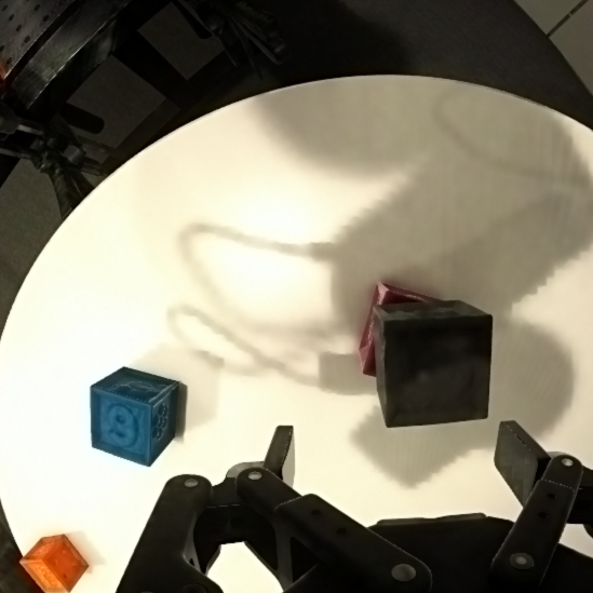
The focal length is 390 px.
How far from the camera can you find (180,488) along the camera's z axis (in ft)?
0.324

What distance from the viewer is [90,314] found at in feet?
1.018

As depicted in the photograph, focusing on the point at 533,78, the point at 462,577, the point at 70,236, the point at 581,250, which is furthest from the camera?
the point at 533,78

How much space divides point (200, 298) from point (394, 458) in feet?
0.665

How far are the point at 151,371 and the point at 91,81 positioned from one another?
46.01 inches

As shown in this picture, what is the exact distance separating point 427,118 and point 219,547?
0.290m

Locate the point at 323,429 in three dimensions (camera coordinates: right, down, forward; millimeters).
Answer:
(21, 105, 300)

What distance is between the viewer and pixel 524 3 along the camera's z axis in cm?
81.2

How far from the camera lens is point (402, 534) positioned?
0.262ft

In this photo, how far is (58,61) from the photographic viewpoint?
0.856ft

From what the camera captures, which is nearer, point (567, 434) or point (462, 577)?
point (462, 577)

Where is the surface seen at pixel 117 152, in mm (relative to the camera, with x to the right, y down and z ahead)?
(-220, -181, 433)

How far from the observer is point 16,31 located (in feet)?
0.814

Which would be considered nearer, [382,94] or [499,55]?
[382,94]

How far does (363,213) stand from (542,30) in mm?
1160

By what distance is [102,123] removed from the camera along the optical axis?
0.440 metres

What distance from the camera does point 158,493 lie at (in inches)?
12.86
